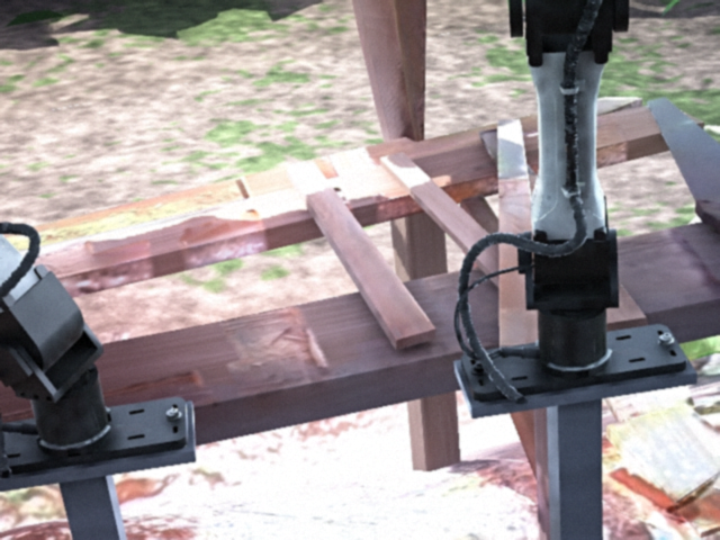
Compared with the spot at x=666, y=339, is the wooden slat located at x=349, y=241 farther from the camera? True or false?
true

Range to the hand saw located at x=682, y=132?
1.86 meters

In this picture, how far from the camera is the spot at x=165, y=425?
1.25 meters

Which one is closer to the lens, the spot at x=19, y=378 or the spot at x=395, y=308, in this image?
the spot at x=19, y=378

